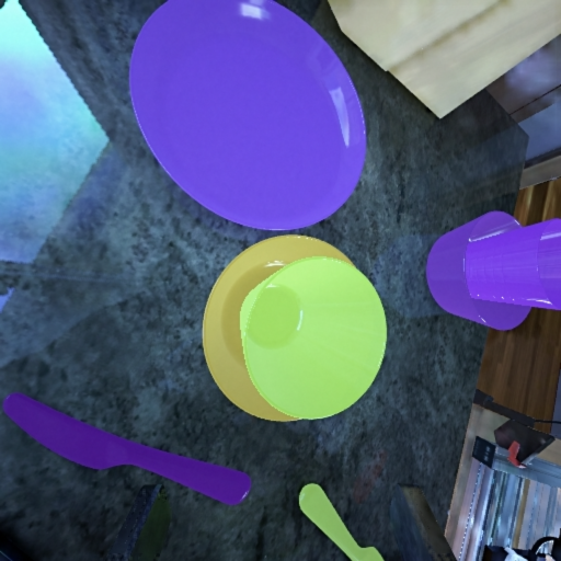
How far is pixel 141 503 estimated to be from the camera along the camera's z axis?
71 millimetres

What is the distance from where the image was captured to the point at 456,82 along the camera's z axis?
22.0 cm

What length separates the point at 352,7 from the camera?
195mm

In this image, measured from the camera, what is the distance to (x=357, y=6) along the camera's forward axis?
19.3cm

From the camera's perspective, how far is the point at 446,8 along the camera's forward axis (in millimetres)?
176

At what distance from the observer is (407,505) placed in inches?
2.80

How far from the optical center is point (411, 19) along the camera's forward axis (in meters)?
0.189

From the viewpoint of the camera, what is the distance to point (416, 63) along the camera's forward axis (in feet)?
0.711

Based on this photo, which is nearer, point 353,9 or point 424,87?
point 353,9

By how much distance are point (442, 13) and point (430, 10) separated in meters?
0.010

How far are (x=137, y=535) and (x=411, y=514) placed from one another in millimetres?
86

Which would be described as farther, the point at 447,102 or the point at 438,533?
the point at 447,102

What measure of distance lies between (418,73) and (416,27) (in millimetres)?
40

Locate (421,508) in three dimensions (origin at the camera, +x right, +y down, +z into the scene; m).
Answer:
(0.046, 0.075, 0.069)

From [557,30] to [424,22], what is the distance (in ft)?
0.324

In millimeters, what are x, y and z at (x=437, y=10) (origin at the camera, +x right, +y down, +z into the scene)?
(133, -228, 179)

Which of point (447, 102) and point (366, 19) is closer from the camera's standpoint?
point (366, 19)
